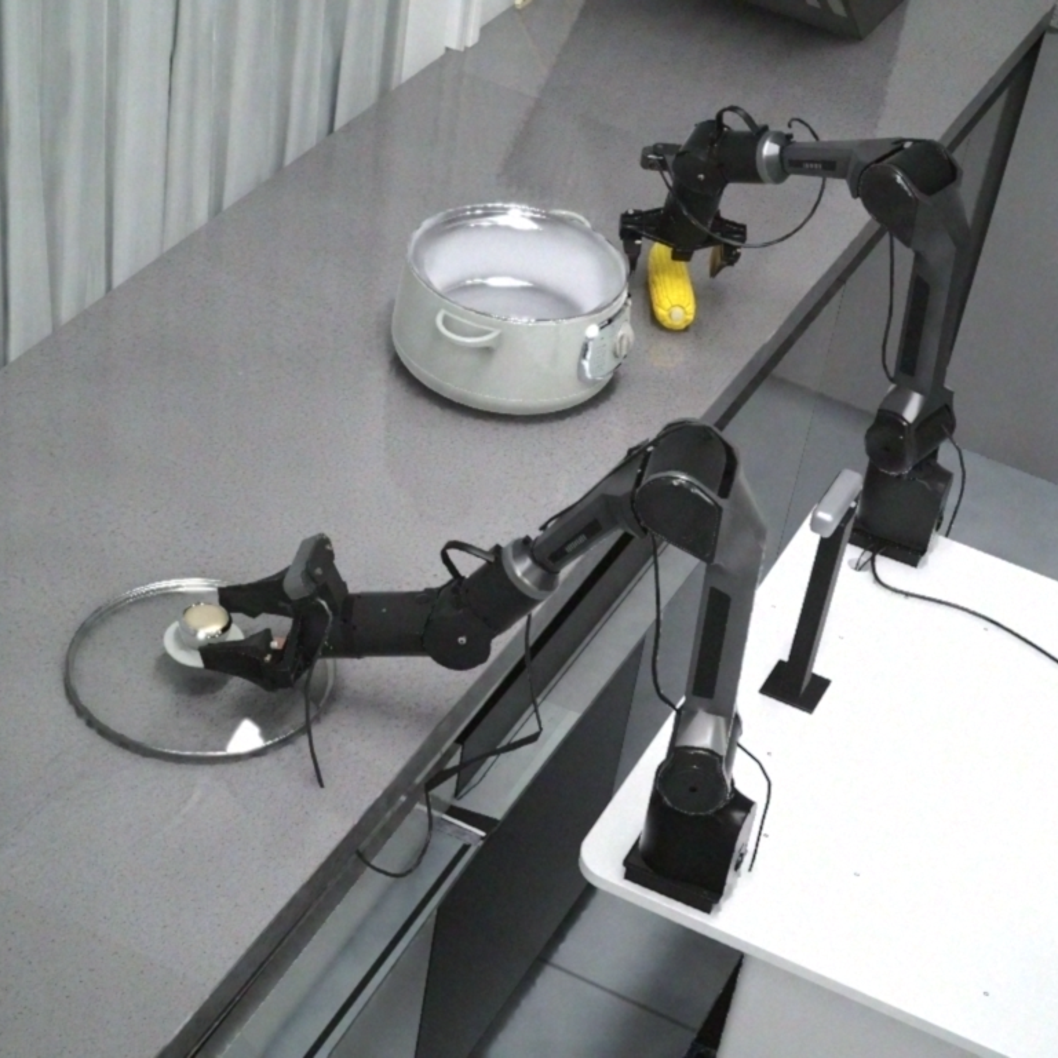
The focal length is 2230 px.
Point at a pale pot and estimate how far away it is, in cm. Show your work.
Position in the image: (460, 312)
Edges: (396, 296), (629, 322)
Span in the image = sqrt((629 - 396)**2 + (322 - 296)**2) = 234 px
Actual span ~ 24.6 cm
Distance from the camera = focal length * actual span / span in the image = 2230 * 24.6 / 234 = 234.4 cm
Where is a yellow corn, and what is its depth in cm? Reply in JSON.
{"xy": [671, 298], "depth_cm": 253.1}
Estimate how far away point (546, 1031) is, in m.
2.822
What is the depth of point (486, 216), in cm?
244.4
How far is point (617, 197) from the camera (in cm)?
279.0
